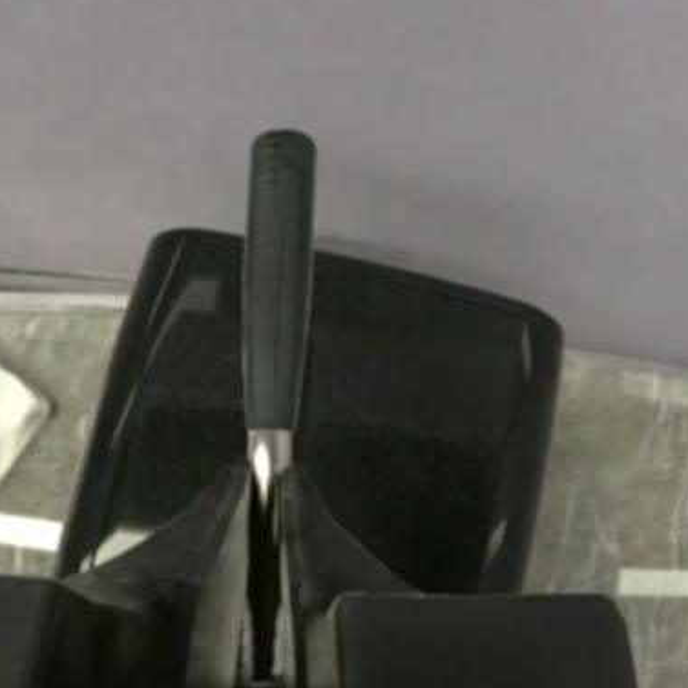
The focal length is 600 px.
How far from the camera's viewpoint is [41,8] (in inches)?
7.46

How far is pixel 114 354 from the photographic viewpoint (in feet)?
0.775

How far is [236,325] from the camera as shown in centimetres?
23.0

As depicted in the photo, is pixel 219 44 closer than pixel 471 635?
No

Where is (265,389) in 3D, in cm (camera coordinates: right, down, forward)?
(-1.8, 1.0, 13.6)

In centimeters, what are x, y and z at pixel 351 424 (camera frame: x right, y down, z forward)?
(0.3, 3.0, 22.0)

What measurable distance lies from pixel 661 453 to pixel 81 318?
459 millimetres

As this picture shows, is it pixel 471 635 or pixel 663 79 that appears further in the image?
pixel 663 79

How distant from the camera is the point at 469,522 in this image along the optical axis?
21.0cm

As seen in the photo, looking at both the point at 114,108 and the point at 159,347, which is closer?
the point at 159,347

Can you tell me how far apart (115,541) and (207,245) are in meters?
0.124

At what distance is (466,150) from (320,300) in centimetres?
9.9

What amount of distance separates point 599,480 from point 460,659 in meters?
0.425

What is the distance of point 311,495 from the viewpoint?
4.61 inches

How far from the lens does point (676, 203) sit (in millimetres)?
262

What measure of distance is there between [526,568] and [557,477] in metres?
0.205

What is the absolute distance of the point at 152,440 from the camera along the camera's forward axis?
0.213m

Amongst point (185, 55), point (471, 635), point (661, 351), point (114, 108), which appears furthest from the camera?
point (661, 351)

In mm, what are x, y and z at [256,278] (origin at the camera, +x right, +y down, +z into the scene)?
(-21, -16, 145)

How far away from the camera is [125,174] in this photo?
30.1 centimetres

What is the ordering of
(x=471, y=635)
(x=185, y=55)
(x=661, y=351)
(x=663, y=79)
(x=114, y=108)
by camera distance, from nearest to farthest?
(x=471, y=635) < (x=663, y=79) < (x=185, y=55) < (x=114, y=108) < (x=661, y=351)

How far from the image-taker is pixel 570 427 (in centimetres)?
41.9

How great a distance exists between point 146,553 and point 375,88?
0.676ft
